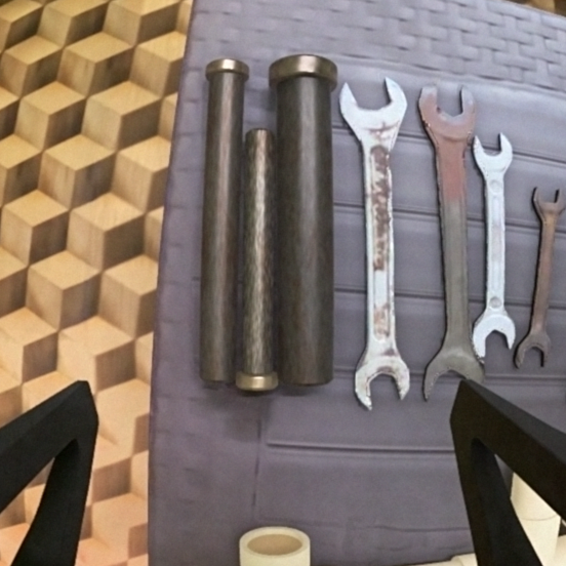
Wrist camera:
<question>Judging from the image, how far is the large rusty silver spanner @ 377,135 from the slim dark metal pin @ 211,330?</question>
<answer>~14.4 cm</answer>
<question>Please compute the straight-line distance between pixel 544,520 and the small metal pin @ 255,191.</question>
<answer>~25.3 cm</answer>
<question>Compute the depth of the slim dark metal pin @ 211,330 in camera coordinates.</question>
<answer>~26.0 cm</answer>
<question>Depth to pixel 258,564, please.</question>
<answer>~24.1 cm</answer>
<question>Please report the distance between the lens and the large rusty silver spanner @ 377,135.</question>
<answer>~28.0 cm</answer>
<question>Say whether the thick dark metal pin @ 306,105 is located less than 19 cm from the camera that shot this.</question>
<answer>no</answer>
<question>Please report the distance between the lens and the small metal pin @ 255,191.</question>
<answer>~26.5 cm</answer>
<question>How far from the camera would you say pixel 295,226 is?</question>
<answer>~25.1 cm</answer>
